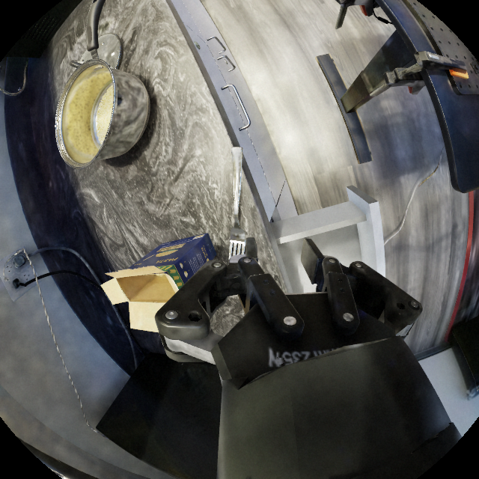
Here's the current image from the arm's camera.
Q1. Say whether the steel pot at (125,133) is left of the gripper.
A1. yep

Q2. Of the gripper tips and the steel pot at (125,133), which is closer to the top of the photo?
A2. The steel pot at (125,133) is nearer the top of the photo than the gripper tips.

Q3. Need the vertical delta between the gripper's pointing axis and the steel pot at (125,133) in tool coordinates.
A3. Looks like 12.2cm up.

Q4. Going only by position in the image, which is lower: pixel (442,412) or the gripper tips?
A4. Pixel (442,412) is lower in the image.

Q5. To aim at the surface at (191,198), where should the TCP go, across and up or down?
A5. 11.2cm to the left and 0.8cm up, then it's aligned.

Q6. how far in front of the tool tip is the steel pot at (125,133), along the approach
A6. Estimated 12.4cm.

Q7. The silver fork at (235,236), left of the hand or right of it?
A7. Easy: left.

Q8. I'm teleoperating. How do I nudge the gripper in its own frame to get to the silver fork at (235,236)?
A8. The fingertips will meet the silver fork at (235,236) after a gripper-frame move of 4.1cm to the left, 5.0cm down and 14.3cm forward.

